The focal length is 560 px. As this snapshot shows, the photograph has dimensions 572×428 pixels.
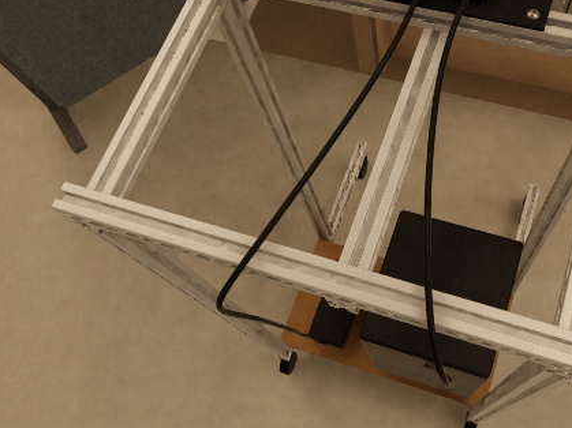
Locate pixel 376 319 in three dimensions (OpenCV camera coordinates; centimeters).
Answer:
(10.9, 12.7, 65.9)

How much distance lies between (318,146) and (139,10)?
468 mm

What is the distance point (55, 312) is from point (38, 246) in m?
0.153

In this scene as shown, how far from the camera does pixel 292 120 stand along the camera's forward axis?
1216 millimetres

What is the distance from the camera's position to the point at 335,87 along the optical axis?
1.226m

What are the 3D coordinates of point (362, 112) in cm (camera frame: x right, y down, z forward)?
(16.5, -21.3, 118.7)

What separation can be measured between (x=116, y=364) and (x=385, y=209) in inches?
33.88

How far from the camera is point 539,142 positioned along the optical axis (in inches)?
42.16

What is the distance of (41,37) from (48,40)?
0.014 m

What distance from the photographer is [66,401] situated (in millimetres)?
1080

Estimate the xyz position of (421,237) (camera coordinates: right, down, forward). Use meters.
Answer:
(0.170, 0.030, 0.686)

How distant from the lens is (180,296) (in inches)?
43.80

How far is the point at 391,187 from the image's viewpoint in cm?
37.1

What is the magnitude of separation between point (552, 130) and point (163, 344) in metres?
0.864

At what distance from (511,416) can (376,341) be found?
1.344 feet

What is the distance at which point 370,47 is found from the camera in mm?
1143

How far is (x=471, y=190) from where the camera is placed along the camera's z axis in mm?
1064

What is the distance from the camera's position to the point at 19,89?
1407 mm
